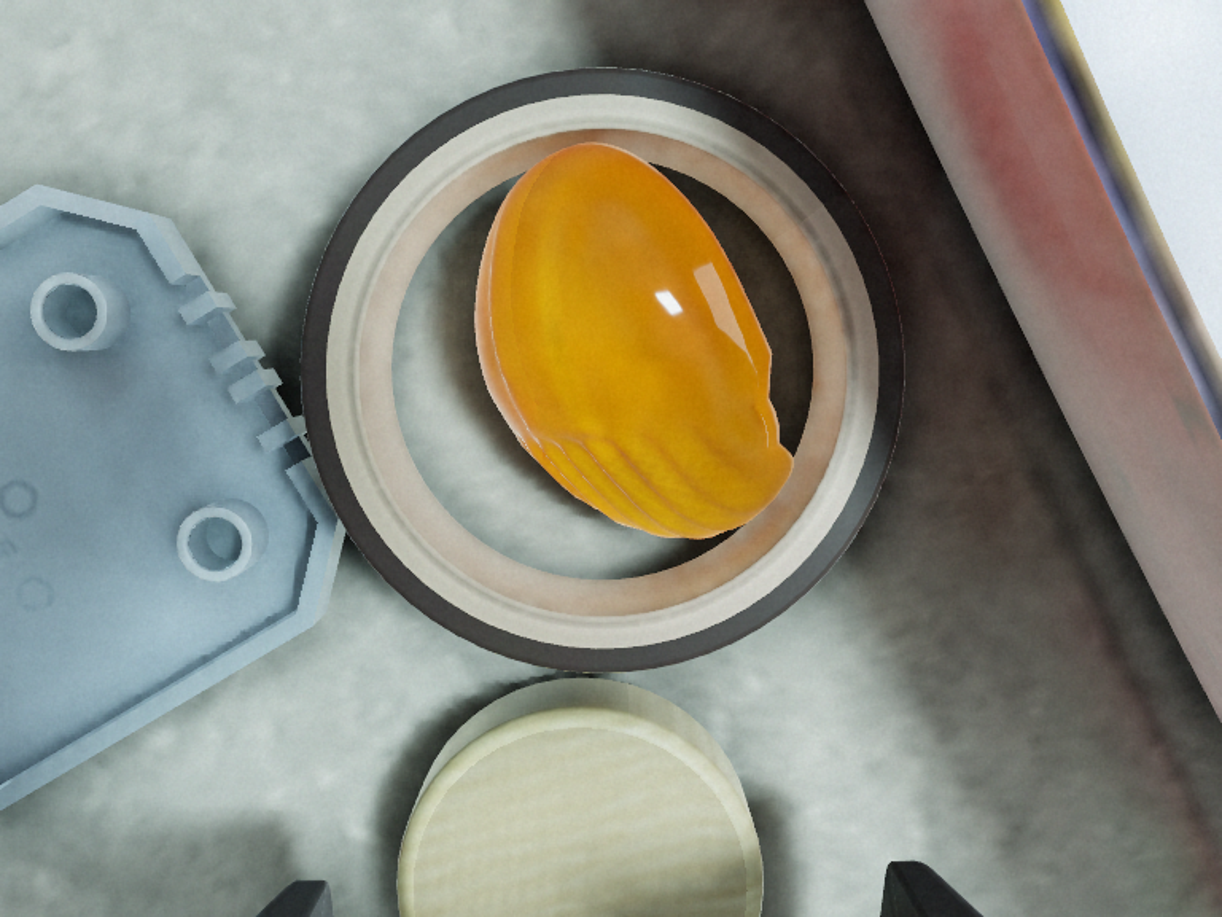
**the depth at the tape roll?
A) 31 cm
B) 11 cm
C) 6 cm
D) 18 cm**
B

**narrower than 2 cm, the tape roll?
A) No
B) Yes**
A

